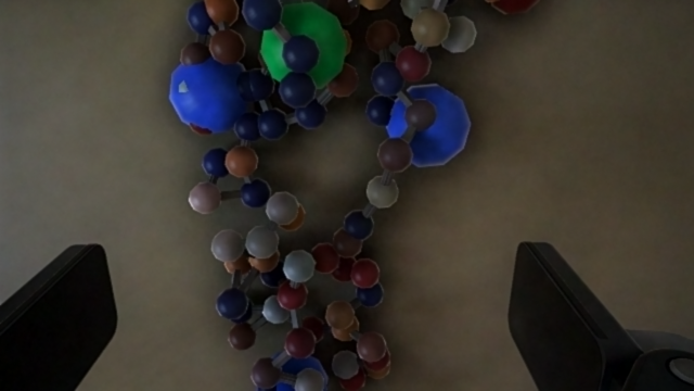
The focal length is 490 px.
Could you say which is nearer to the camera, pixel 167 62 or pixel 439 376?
pixel 167 62

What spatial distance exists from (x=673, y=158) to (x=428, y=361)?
9.7cm

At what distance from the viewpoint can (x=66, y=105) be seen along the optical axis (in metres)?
0.139

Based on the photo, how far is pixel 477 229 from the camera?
151 mm

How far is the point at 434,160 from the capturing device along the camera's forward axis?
12.9 centimetres

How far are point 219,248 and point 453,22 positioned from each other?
80 mm

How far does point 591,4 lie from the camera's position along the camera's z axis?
5.11 inches

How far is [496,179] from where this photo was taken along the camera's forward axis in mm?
145

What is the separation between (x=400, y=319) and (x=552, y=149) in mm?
70

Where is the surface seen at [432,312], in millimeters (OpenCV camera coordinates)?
(28, 38, 160)

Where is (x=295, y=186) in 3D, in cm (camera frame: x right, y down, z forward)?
(-1.5, -0.3, 14.7)

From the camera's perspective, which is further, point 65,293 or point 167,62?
point 167,62

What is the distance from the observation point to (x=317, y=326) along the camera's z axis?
0.501 feet

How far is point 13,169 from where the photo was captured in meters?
0.145

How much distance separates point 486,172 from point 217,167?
3.02 inches

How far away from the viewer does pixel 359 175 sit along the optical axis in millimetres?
145

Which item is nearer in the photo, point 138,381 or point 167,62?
point 167,62

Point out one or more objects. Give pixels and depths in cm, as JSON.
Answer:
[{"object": "molecule model", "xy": [300, 34], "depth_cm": 11.1}]
